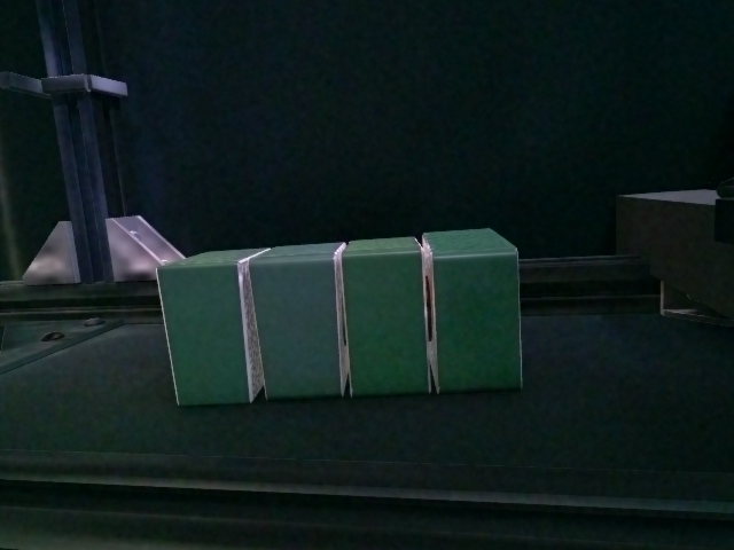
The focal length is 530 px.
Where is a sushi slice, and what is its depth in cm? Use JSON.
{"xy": [379, 298], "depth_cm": 12.9}
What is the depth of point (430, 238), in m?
0.147
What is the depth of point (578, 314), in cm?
20.1
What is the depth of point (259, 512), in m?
0.062
